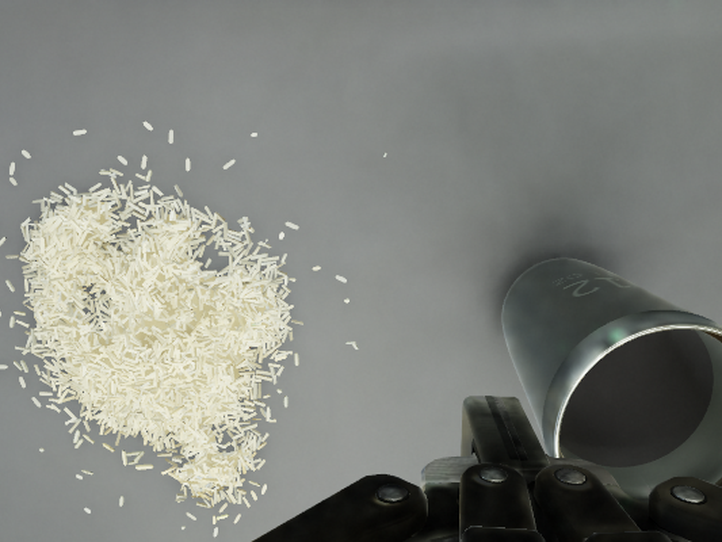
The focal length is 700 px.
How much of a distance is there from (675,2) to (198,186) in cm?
23.9

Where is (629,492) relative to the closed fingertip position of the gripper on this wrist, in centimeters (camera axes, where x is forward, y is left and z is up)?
(7.6, -6.3, -4.0)

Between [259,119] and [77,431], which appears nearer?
[259,119]

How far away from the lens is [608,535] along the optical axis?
9.8 centimetres

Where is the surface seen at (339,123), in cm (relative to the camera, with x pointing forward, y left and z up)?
(33.5, 1.0, 7.0)

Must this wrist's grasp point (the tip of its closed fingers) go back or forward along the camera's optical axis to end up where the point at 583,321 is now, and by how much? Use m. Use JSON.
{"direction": "forward", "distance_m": 0.069}

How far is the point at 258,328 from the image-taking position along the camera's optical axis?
0.355 meters

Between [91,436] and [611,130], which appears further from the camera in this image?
[91,436]

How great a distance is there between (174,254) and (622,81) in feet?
0.750

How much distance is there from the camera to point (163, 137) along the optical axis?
338 millimetres

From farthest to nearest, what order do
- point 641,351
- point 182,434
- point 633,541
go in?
point 182,434 → point 641,351 → point 633,541

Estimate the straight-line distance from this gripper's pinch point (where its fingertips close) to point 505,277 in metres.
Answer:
0.190

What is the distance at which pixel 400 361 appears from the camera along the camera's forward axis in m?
0.361

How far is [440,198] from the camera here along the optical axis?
34.2cm

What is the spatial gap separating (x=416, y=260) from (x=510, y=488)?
23.5cm

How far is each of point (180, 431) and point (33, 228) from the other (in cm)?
12.4

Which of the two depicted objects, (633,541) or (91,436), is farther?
(91,436)

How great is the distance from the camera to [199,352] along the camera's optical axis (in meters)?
0.350

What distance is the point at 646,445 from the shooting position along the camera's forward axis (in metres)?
0.268

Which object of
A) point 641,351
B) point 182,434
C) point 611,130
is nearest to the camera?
point 641,351

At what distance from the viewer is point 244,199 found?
34.4 cm

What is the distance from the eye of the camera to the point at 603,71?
327 millimetres

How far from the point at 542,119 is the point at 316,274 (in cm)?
13.3

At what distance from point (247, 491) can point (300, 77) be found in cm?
21.6

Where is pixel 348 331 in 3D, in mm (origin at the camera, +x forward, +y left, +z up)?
(358, 6, -31)

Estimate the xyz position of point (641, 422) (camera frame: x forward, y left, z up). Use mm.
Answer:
(282, -113, -61)

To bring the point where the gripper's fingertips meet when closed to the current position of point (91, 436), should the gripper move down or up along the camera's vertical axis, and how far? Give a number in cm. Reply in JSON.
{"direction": "down", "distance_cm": 4.9}
